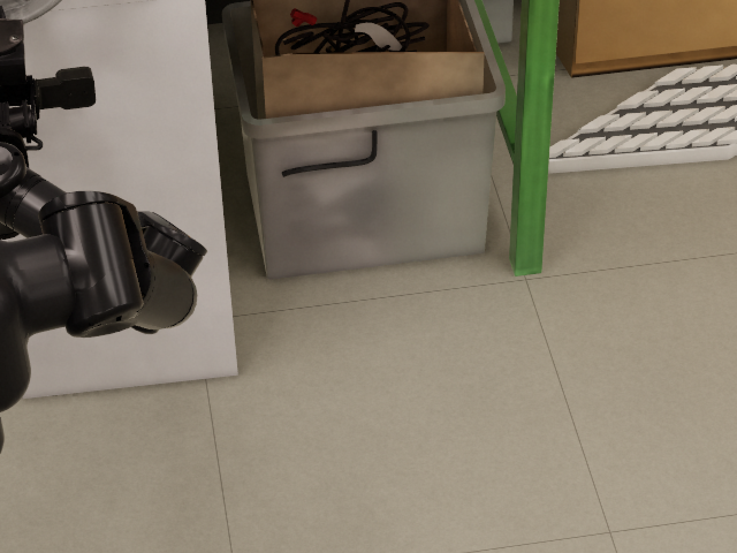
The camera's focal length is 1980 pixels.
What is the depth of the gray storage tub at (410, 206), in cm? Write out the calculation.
Actual size ≈ 44.0 cm
Edge pixels: (243, 142), (496, 111)
Size in the image = sqrt((496 - 243)^2 + (142 - 111)^2) = 255 px
Depth = focal length * actual size / size in the image = 1980 * 44.0 / 255 = 341.6 cm
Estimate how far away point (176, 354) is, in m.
3.363
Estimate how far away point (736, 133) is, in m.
3.831
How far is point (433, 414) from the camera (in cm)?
335.3
